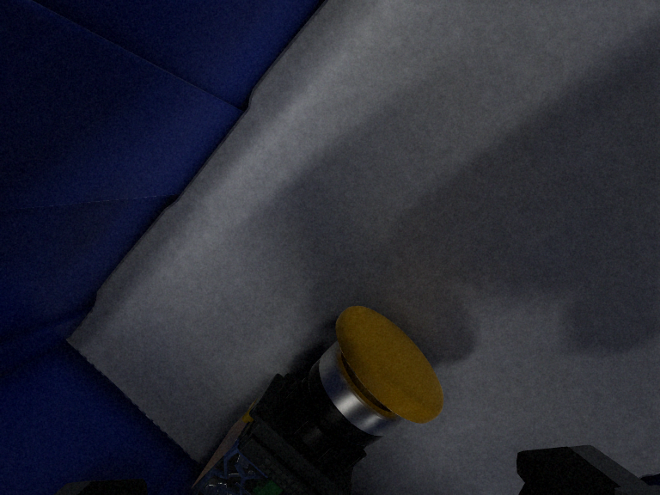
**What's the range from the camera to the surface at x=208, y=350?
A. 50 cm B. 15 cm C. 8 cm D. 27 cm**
B

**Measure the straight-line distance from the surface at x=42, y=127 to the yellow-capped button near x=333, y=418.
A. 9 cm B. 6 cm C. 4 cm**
A

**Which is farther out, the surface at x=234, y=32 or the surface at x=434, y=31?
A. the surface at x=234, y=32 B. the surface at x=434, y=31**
B

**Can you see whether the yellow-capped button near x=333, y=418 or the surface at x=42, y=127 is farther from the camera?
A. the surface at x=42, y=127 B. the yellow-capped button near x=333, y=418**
B

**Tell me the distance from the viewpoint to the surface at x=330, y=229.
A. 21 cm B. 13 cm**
B

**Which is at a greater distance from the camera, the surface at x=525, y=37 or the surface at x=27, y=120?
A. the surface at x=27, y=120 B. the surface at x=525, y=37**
B

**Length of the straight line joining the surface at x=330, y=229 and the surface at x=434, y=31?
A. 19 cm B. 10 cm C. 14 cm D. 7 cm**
D

